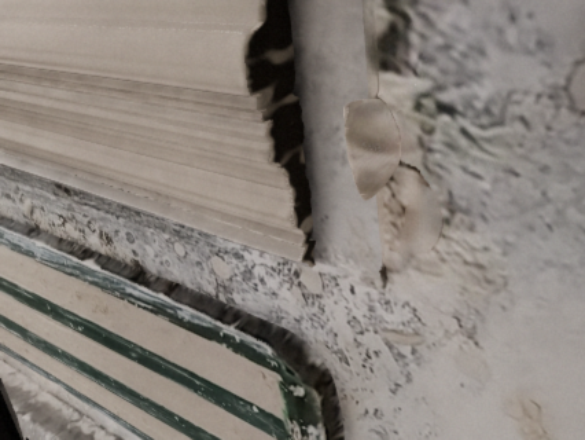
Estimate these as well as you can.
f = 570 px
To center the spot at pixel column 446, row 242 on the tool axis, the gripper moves 5.1 cm to the right and 8.3 cm down.
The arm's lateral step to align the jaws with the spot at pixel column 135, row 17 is 11.1 cm to the left.
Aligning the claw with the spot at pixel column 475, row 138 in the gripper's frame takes 5.8 cm to the right and 2.6 cm down.
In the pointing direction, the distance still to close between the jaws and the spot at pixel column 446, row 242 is 13.3 cm.
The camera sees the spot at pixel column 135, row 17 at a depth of 30.3 cm.
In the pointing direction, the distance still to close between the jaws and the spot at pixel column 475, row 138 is 12.7 cm.
